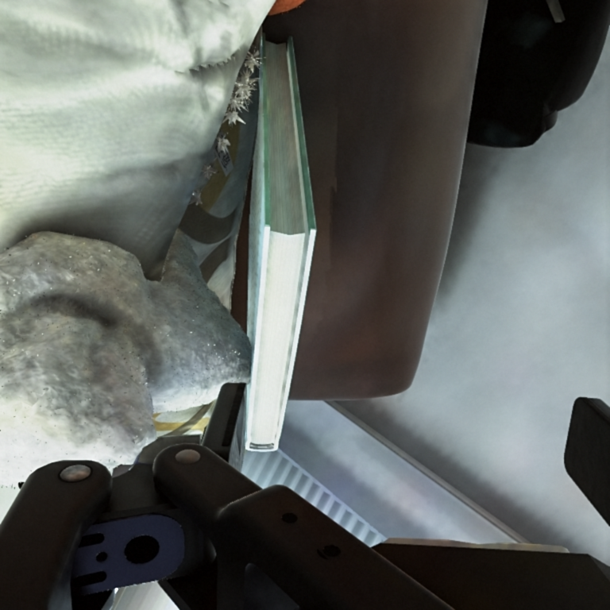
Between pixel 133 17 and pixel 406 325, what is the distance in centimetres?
47.2

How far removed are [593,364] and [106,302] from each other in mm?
693

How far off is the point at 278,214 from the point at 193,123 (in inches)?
2.42

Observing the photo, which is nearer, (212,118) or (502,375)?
(212,118)

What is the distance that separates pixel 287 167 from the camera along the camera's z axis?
0.285m

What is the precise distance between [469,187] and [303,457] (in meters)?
0.490

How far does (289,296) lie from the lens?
268 mm

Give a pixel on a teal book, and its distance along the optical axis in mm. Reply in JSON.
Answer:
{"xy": [268, 314], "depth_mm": 274}

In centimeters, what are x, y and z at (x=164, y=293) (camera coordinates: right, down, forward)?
(-6.8, -0.6, 28.1)

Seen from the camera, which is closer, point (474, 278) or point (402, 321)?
point (402, 321)

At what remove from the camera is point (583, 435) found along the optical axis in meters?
0.147

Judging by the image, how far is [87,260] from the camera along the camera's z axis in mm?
252

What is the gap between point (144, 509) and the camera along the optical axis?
0.335ft

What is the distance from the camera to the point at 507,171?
880 millimetres

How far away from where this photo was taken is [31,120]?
0.239 meters

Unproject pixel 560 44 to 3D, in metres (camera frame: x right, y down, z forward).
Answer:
(0.299, -0.306, 0.681)

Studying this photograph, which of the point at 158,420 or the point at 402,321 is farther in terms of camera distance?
the point at 402,321

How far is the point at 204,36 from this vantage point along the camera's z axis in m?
0.246
